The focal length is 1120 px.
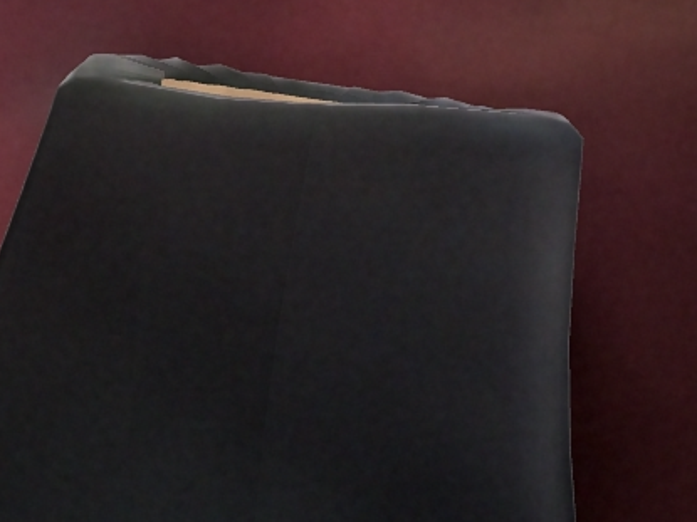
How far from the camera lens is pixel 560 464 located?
0.088 m

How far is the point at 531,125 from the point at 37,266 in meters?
0.042

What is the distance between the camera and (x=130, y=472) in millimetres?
83

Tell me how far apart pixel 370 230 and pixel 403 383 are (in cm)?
1.2

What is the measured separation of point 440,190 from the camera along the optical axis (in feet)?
0.299

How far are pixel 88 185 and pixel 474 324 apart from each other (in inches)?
1.29

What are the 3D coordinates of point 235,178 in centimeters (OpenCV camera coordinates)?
(-0.9, -0.7, 8.9)

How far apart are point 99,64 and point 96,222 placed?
19 millimetres

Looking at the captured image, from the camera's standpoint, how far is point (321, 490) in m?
0.085

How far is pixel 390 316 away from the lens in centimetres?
8.9

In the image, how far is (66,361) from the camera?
0.278ft

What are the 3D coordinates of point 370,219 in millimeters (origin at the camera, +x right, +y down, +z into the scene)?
(2, -3, 90)

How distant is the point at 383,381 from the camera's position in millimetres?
88

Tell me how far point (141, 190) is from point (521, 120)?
32 millimetres

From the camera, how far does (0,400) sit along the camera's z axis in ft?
0.274

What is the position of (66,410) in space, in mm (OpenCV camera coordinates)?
(-22, 11, 84)

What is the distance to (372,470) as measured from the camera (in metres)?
0.086
